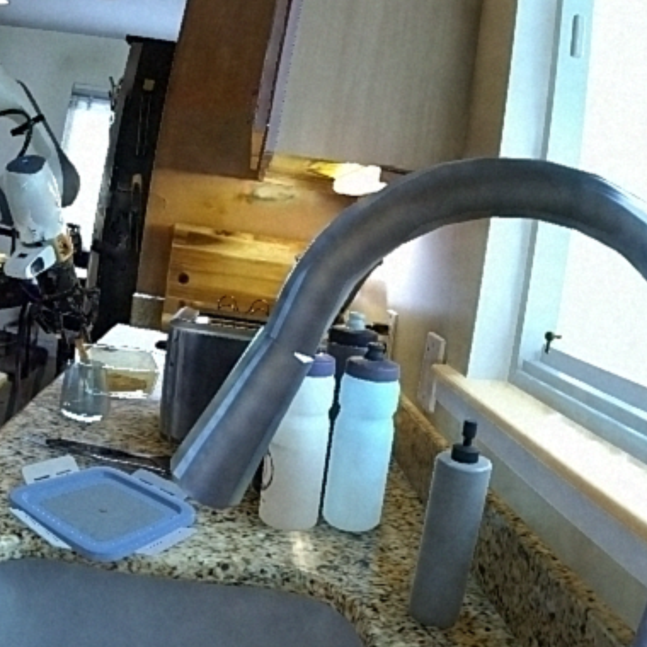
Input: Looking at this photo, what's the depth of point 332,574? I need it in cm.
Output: 64.8 cm
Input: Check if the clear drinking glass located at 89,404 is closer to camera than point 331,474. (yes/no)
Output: no
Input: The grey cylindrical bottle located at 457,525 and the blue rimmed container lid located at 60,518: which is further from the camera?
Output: the blue rimmed container lid
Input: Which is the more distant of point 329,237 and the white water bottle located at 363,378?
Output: the white water bottle located at 363,378
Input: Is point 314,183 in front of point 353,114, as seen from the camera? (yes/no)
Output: no
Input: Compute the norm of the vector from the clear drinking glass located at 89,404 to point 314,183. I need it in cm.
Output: 101.0 cm
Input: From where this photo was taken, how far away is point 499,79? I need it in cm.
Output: 78.9 cm
